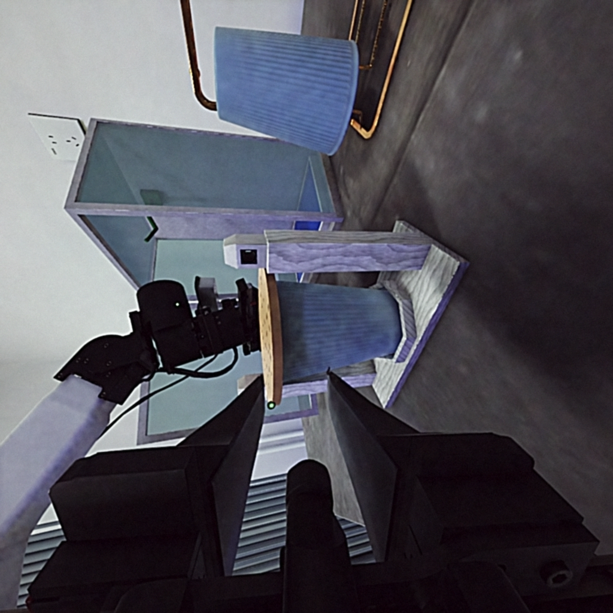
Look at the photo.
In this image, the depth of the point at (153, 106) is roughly 21.0 inches.
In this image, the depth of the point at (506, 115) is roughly 5.0 inches.
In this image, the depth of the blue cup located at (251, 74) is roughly 7.2 inches.
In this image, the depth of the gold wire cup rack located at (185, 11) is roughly 7.9 inches.
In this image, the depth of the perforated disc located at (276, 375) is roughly 5.8 inches.
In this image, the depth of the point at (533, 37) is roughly 4.5 inches.
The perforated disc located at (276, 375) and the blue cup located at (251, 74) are 8.5 inches apart.
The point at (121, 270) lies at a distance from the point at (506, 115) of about 17.1 inches.
